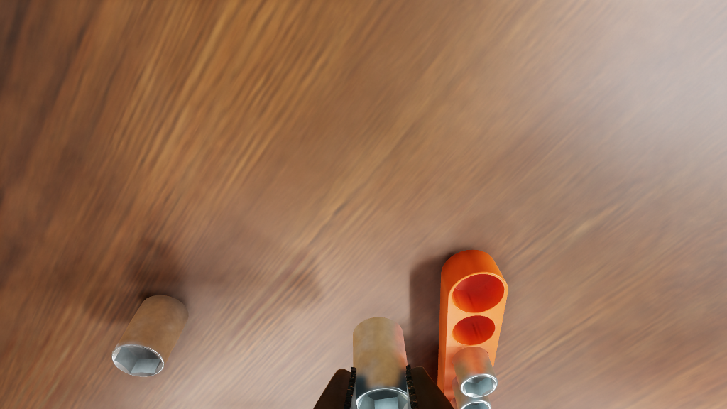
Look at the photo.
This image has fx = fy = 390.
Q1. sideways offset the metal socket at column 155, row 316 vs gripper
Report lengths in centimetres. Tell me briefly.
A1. 7.1 cm left, more or less.

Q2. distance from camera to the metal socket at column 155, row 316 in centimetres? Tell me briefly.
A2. 12.3 cm, roughly.

